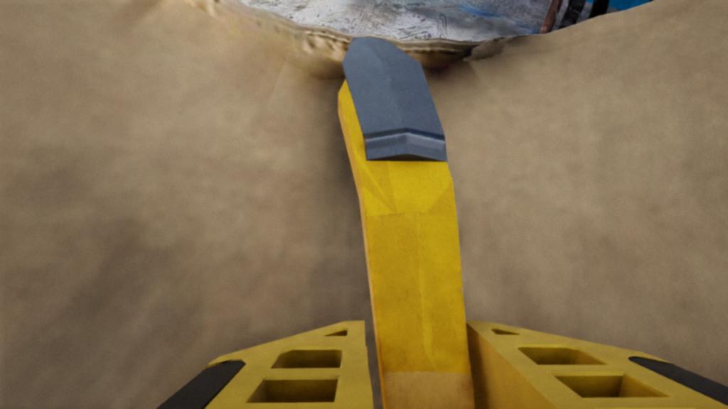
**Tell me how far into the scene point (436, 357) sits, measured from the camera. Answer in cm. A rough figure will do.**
Around 7 centimeters.

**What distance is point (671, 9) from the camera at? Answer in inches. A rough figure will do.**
Its depth is about 6 inches.

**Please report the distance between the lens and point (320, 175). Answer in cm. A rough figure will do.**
The camera is 14 centimeters from point (320, 175).

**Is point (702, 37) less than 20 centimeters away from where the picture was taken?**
Yes

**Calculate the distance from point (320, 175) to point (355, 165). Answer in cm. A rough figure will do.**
Just about 4 centimeters.

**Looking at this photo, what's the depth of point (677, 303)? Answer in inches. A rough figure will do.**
Roughly 4 inches from the viewpoint.

